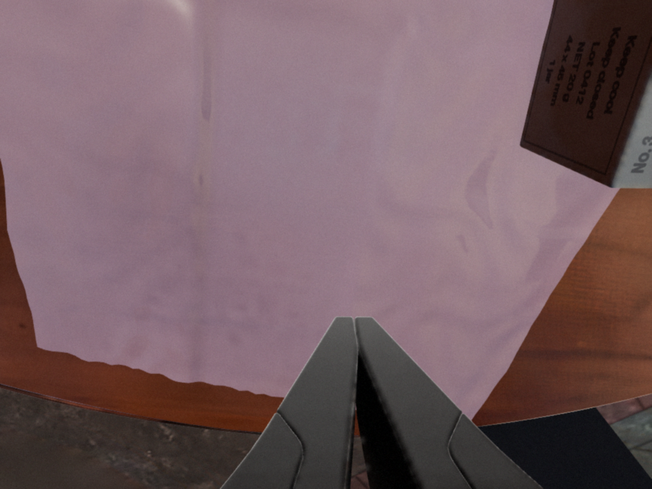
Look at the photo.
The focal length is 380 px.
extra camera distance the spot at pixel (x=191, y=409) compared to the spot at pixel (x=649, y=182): 3.6 inches
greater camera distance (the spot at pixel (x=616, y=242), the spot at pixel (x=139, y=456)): The spot at pixel (x=139, y=456)
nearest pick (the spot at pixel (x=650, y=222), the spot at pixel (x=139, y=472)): The spot at pixel (x=650, y=222)
